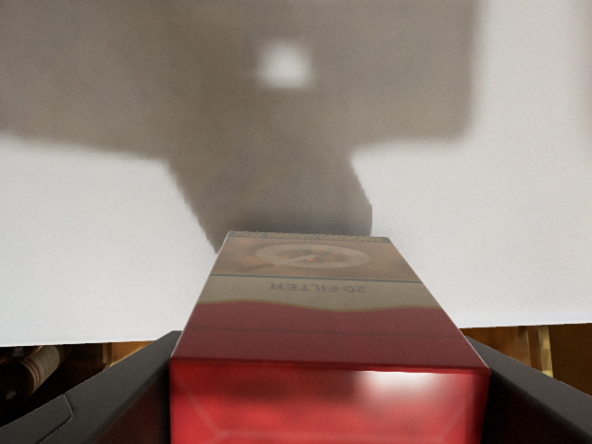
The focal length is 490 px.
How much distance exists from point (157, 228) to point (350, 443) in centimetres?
11.6

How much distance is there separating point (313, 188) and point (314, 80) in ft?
0.13

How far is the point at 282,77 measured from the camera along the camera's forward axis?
172 millimetres

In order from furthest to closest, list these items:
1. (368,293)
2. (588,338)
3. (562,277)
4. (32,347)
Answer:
(32,347) > (588,338) > (562,277) > (368,293)

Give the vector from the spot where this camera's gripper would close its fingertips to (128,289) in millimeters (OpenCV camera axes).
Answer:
(-67, -4, 74)

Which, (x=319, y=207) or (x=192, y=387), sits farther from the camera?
(x=319, y=207)

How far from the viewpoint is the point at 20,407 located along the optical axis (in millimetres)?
874

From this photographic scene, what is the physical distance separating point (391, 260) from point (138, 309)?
0.10m

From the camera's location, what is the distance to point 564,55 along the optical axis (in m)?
0.18

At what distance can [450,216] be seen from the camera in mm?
184

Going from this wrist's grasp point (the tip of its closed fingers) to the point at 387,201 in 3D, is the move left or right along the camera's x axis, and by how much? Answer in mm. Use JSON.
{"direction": "right", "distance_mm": 30}

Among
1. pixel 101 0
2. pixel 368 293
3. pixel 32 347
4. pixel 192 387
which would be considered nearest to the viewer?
pixel 192 387

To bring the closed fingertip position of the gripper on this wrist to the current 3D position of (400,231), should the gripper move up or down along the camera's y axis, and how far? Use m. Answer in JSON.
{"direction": "up", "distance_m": 0.026}

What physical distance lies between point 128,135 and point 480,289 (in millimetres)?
144

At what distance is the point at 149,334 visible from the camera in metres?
0.19

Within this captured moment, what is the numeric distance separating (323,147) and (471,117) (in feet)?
0.18

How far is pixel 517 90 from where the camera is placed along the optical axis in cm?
17.7

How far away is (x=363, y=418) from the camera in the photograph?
0.280 feet

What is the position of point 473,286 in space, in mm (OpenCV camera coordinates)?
(68, 25, 189)

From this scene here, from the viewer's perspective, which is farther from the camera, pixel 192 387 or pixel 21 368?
pixel 21 368

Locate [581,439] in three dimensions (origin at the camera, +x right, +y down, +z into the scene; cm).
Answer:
(3.8, 2.9, 6.5)

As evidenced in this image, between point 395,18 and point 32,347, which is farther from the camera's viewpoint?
point 32,347

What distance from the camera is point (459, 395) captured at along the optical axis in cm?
8.5

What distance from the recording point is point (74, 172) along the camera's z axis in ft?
0.57

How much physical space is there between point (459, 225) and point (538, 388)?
0.11 m

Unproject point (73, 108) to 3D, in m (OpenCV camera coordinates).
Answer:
(-0.078, -0.040, 0.170)

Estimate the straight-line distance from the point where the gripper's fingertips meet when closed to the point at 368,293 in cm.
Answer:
2.0
